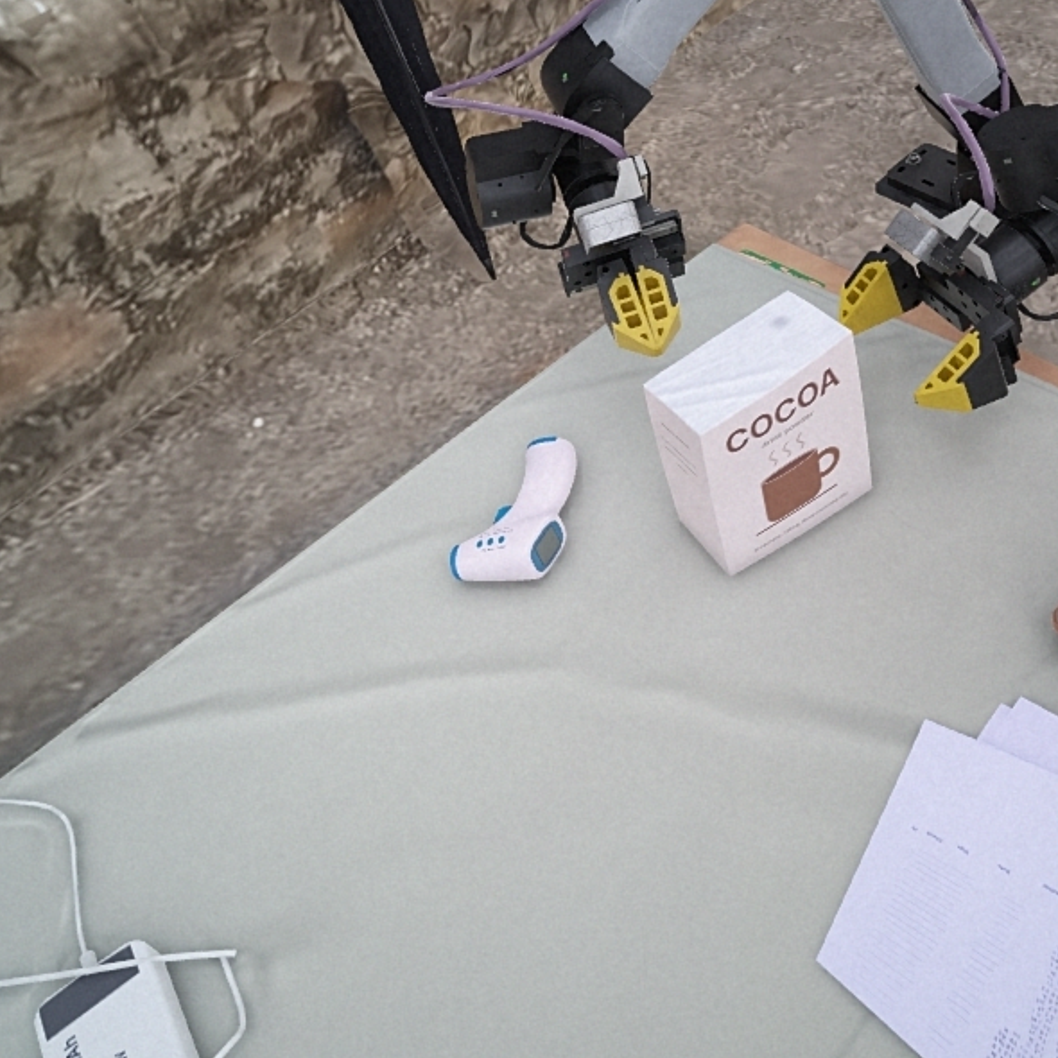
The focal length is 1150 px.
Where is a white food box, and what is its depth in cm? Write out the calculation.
Location: (770, 424)
Edges: (670, 491), (858, 371)
Size in pixels = sqrt((858 - 670)^2 + (491 - 371)^2) = 223 px
Real size ≈ 16.9 cm
Depth = focal length * real size / size in pixels = 1150 * 16.9 / 223 = 87.2 cm
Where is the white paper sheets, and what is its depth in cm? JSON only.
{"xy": [994, 881], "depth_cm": 69.5}
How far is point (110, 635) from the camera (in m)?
1.48
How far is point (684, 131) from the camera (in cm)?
207.3
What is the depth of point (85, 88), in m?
1.40
